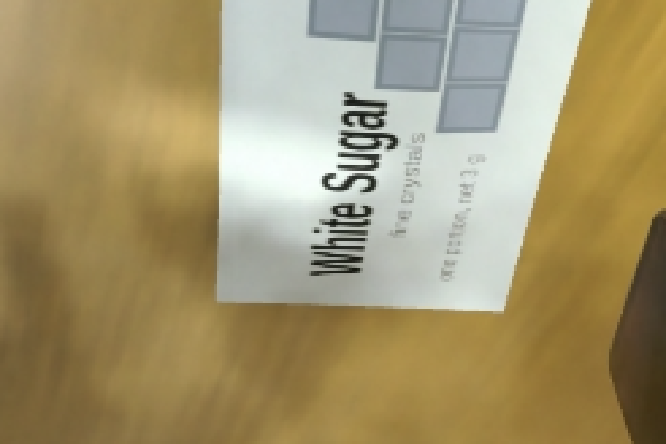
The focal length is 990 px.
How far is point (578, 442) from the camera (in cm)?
15.5
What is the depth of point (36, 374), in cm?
14.4
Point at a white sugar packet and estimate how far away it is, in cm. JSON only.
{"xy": [356, 20], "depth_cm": 9.8}
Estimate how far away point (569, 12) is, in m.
0.098
